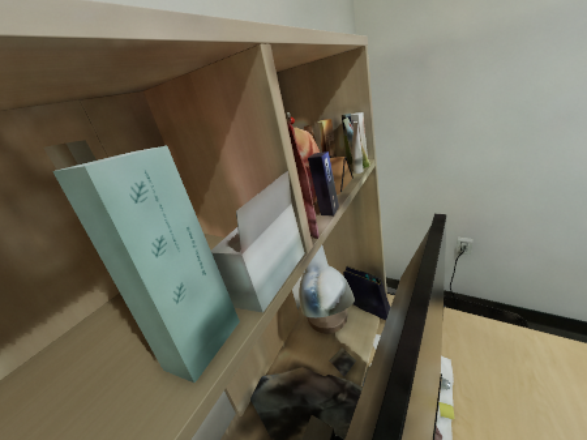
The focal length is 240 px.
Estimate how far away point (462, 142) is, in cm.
115.8
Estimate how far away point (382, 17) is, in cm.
110.8
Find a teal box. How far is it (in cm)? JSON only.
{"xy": [145, 189], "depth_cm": 17.7}
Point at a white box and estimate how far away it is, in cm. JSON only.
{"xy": [244, 269], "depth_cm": 24.5}
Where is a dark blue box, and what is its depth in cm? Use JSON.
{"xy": [331, 204], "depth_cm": 41.0}
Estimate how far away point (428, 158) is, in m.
1.26
